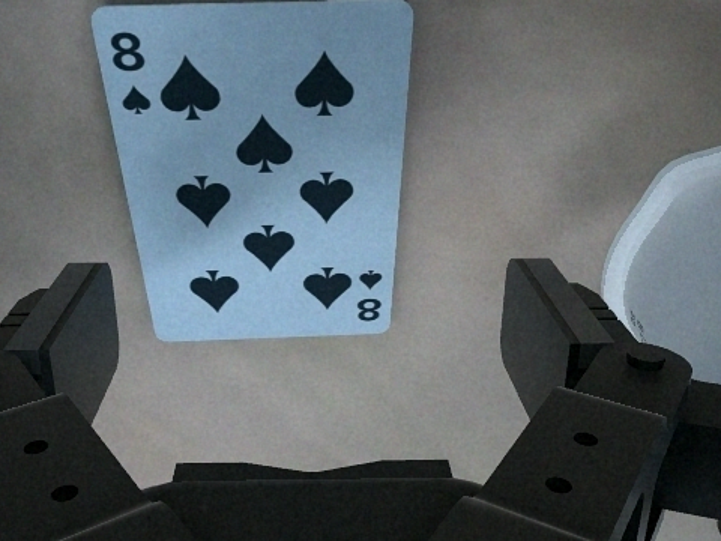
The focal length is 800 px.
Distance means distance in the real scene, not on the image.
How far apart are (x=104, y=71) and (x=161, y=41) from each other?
1.3 centimetres

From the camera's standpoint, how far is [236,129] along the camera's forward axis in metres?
0.156

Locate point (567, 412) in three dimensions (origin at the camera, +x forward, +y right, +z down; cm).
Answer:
(8.9, 2.3, 1.6)

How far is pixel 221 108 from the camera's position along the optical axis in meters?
0.153

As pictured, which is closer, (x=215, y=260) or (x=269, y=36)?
(x=269, y=36)

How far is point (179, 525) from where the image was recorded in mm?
67

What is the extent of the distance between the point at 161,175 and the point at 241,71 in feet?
0.095

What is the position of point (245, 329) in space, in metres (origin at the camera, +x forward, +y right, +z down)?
(0.195, -0.028, 0.014)

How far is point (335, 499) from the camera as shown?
8.4 centimetres

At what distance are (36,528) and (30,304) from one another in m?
0.074

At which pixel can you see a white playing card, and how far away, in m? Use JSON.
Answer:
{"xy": [314, 92], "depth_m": 0.152}

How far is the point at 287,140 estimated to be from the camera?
159 mm

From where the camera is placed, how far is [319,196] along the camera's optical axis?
16.9 cm

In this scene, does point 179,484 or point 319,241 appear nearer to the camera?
point 179,484

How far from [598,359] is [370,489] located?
42mm

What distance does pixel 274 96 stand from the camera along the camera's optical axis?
0.152m

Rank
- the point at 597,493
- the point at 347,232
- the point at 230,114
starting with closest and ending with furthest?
the point at 597,493
the point at 230,114
the point at 347,232

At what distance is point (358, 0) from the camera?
141 millimetres
